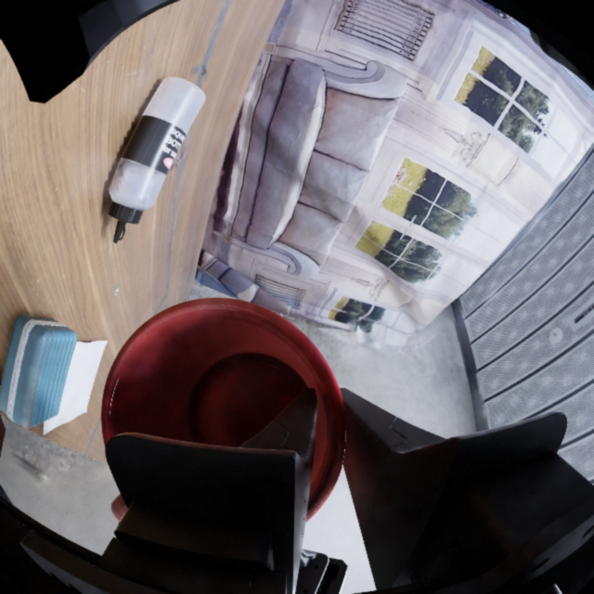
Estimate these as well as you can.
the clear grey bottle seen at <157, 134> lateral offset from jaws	left: 16.1 cm
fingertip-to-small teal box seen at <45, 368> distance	26.6 cm
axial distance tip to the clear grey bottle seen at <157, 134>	17.0 cm
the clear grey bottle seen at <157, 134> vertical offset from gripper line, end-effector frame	up: 19.5 cm
